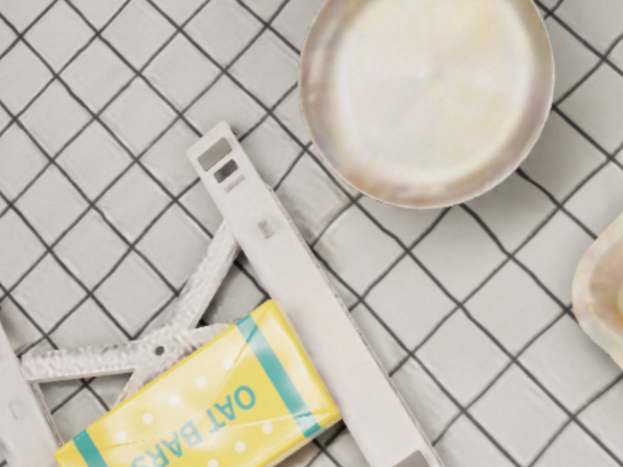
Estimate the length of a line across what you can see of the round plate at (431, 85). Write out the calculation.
Actual size ≈ 13.9 cm
Edges: (307, 131), (546, 25)
Size in the image = √((546 - 307)² + (131 - 25)²) = 261 px
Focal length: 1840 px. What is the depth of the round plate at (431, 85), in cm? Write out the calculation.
Distance from the camera = focal length × actual size / size in the image = 1840 × 13.9 / 261 = 98.0 cm
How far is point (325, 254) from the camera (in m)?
1.042
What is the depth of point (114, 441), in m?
1.008
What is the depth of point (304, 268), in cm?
102.4
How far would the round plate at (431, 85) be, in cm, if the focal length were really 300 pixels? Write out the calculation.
Distance from the camera = focal length × actual size / size in the image = 300 × 13.9 / 261 = 16.0 cm
